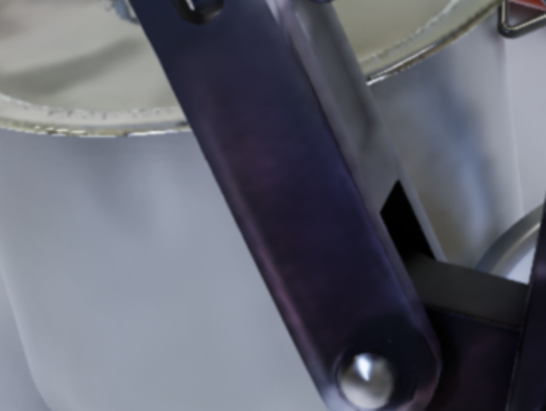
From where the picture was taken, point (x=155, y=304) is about 26.7 centimetres away.
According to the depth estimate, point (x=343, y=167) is 16.0 centimetres from the camera.
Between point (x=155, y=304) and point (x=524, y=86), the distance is 14.5 centimetres.
